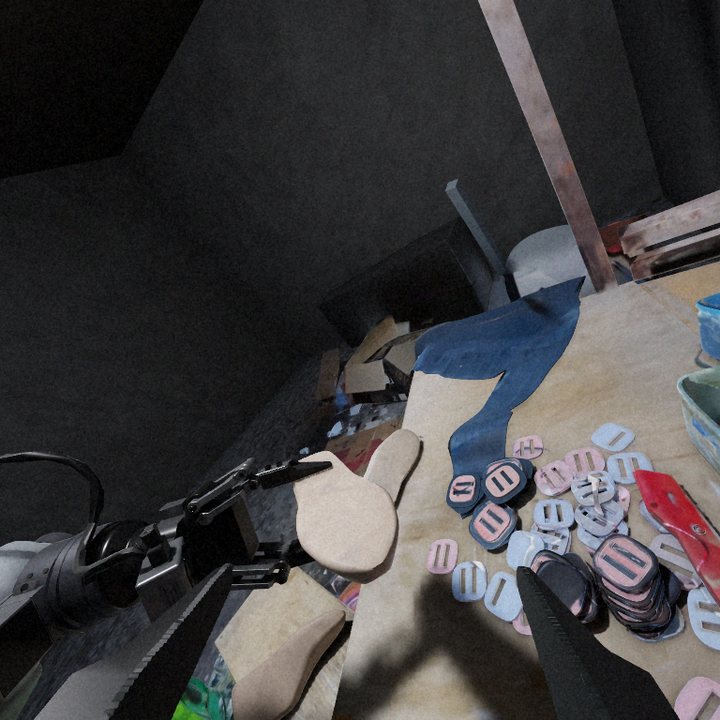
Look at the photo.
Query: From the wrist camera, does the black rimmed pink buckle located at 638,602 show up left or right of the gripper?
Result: right
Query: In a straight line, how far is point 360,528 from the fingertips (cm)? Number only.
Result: 10.6
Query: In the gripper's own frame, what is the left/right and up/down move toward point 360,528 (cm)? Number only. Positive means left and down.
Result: [+1.7, +5.8]
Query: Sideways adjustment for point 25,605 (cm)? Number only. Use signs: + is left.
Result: +25.8
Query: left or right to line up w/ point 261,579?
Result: left
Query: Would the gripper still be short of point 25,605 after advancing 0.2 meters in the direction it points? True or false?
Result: false
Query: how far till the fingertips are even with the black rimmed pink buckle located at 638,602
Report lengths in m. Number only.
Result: 0.140
